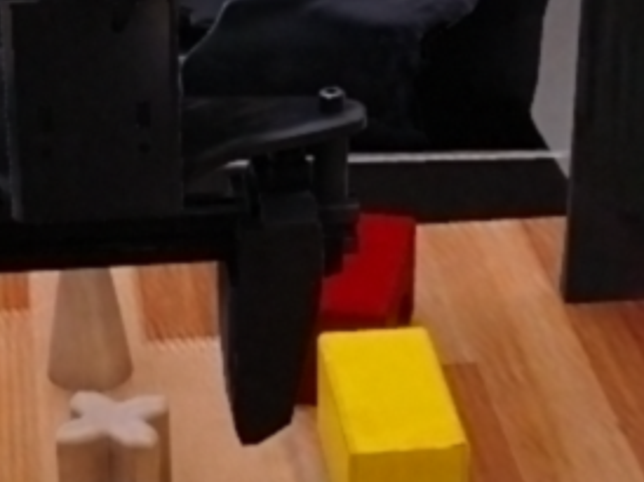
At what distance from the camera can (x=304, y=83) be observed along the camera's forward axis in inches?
31.98

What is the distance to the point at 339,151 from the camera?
438 millimetres

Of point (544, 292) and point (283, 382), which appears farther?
point (544, 292)

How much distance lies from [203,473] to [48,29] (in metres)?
0.23

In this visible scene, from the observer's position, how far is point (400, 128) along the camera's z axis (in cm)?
82.6

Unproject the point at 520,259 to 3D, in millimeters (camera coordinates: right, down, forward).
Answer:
(59, 6, 704)

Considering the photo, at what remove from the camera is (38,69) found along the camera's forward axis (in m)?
0.39

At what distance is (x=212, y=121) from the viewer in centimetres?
43.2

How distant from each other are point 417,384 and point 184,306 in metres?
0.12

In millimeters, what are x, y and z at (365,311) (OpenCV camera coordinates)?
(11, 18, 610)

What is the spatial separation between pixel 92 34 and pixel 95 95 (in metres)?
0.01

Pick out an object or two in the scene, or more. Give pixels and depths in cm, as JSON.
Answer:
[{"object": "yellow block", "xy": [372, 436], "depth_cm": 55.5}]

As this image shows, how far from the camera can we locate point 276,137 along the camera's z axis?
42.5cm

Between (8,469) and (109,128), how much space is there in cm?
22.1

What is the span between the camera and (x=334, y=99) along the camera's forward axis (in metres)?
0.43

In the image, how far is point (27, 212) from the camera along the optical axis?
0.40 m
